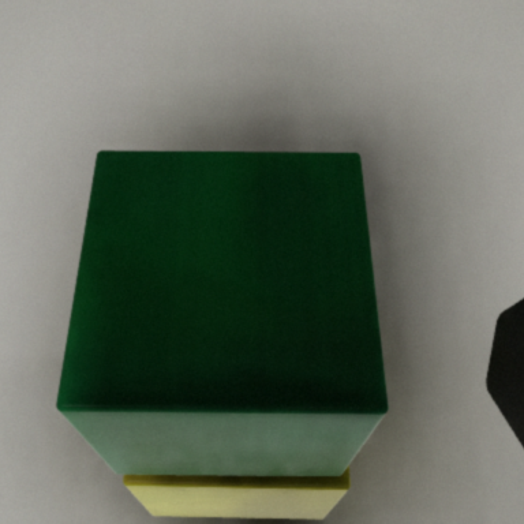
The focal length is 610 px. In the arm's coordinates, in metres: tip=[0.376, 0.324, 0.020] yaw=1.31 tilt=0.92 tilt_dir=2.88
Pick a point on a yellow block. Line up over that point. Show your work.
Yellow block: pixel (283, 493)
Spot straight below the gripper: (222, 375)
Error right in the image ≈ 0.012 m
Error up in the image ≈ -0.007 m
Image right, in the arm's axes = (cos(yaw), sin(yaw)) = (cos(1.31), sin(1.31)) = (0.258, 0.966)
Image up, in the arm's axes = (-sin(yaw), cos(yaw)) = (-0.966, 0.258)
Move = error right × image right + error up × image up = 0.012 × (0.258, 0.966) + (-0.007) × (-0.966, 0.258) = (0.010, 0.010) m
Goal = tip + move = (0.376, 0.324) + (0.010, 0.010) = (0.386, 0.334) m
Distance to move = √(0.010² + 0.010²) = 0.014 m
Lined up before the move (within 0.02 m)? 0.014 < 0.02, so yes
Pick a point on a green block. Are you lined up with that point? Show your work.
Green block: pixel (265, 255)
Spot straight below the gripper: (222, 375)
Error right in the image ≈ 0.007 m
Error up in the image ≈ 0.021 m
Image right, in the arm's axes = (cos(yaw), sin(yaw)) = (cos(1.31), sin(1.31)) = (0.258, 0.966)
Image up, in the arm's axes = (-sin(yaw), cos(yaw)) = (-0.966, 0.258)
Move = error right × image right + error up × image up = 0.007 × (0.258, 0.966) + 0.021 × (-0.966, 0.258) = (-0.018, 0.012) m
Goal = tip + move = (0.376, 0.324) + (-0.018, 0.012) = (0.358, 0.336) m
Distance to move = √((-0.018)² + 0.012²) = 0.022 m
Lined up (within 0.02 m)? 0.022 ≥ 0.02, so no
